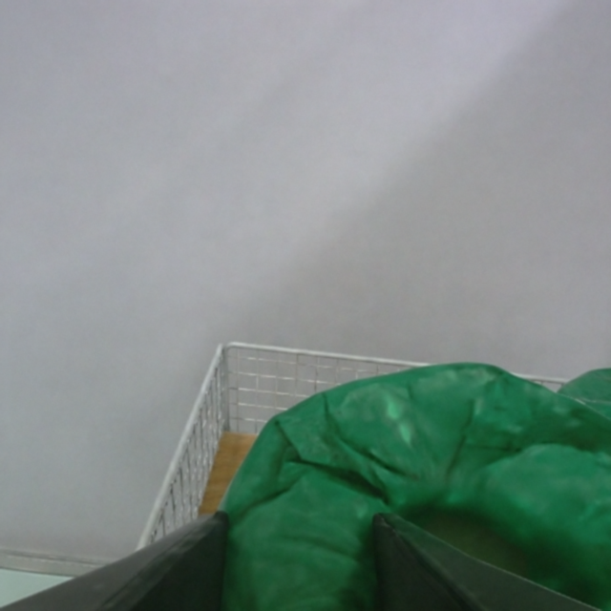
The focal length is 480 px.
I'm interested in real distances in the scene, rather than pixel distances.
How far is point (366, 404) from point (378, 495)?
0.024 m

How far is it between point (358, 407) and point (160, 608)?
0.237 feet

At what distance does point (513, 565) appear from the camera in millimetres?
109

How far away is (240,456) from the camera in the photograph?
313mm

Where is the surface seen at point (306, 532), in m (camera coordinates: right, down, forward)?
(0.000, 0.048, 0.101)

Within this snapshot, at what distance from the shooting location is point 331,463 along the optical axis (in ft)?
0.365

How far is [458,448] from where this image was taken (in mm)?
116

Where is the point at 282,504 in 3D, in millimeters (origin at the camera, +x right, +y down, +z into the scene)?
(-5, 43, 104)

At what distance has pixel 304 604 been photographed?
0.310 ft

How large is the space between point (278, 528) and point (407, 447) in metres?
0.036

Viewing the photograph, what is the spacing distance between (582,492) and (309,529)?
0.060m

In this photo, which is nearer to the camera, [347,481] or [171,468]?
[347,481]

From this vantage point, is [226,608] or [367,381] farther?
[367,381]

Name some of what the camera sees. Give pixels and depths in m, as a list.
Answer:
- white wire shelf (223, 383): 0.323 m

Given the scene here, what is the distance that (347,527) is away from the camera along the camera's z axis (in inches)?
3.97

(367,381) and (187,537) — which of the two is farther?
(367,381)

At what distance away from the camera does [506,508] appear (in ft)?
0.351

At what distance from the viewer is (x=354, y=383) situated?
0.419 ft
